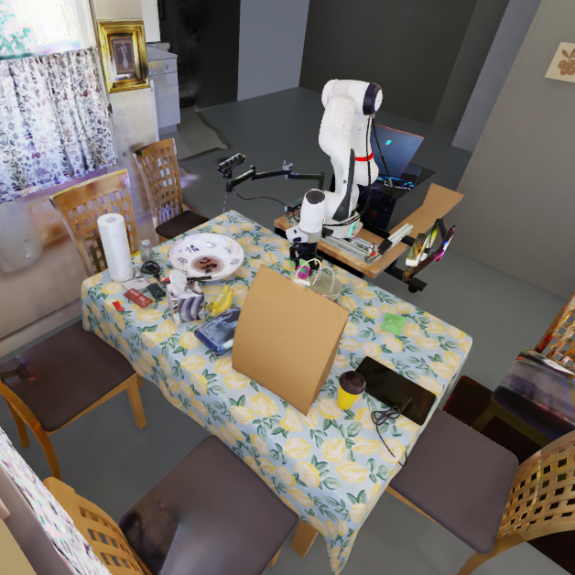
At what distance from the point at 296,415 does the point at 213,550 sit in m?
0.46

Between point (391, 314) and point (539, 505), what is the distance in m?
0.77

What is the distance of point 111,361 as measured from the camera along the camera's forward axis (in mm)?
1595

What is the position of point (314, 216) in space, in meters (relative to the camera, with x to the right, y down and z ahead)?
(0.094, -0.251, 1.364)

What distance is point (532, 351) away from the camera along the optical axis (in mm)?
1938

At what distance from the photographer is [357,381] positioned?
3.916 feet

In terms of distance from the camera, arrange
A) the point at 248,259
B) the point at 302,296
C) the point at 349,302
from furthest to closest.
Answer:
the point at 248,259, the point at 349,302, the point at 302,296

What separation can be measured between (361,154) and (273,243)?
0.61m

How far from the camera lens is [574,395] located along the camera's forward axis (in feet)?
5.78

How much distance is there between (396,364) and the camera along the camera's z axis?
56.42 inches

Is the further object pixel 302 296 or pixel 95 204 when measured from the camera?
pixel 95 204

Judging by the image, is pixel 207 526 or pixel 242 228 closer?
pixel 207 526

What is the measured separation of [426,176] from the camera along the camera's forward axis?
2.13 meters

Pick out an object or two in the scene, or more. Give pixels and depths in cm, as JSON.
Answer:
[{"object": "black tablet", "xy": [394, 385], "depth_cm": 135.0}, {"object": "large white patterned bowl", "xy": [183, 257], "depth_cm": 173.3}, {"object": "brown paper bag", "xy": [276, 309], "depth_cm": 114.8}, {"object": "chair", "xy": [446, 465], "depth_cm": 144.1}]

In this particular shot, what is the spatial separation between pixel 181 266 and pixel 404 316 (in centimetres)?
98.6

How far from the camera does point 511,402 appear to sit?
5.537 ft

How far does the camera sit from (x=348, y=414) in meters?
1.25

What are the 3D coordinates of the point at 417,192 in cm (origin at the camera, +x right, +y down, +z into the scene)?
(69.7, -50.8, 211.2)
